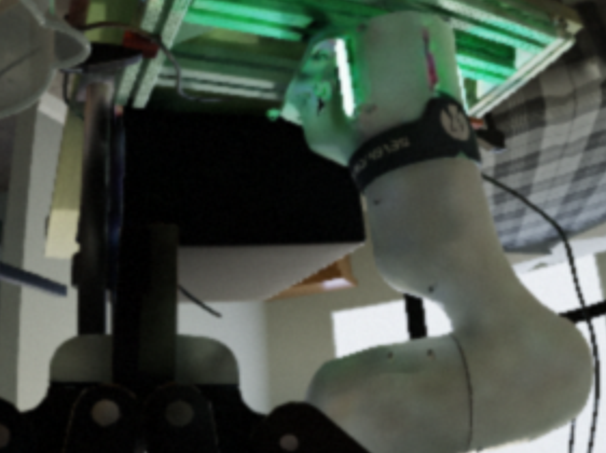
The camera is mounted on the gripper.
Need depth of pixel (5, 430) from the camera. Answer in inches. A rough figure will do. 3 in
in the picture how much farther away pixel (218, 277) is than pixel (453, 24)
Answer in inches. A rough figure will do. 12 in
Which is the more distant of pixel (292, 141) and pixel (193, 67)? pixel (292, 141)
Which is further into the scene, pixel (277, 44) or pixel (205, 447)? pixel (277, 44)
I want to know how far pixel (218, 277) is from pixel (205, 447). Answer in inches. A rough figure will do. 29 in
